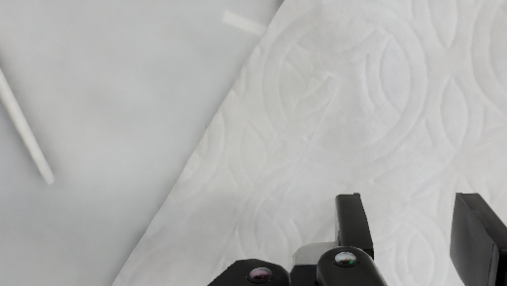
| the pale long stick horizontal side vs hand | left |
| end effector tip to the spot at pixel x=398, y=276 distance (cm) | 6 |
| the spot at pixel x=481, y=50 left/right from fingers (cm; positive means left) | -3 |
| the pale long stick forward distance from tips along the tool axis (cm) | 5 |
| forward gap from the jaw tips along the tool axis to the spot at pixel x=481, y=50 (cm) | 5 |
| the pale long stick vertical misalignment, end effector frame (cm; use signs: + is down) | -2 |
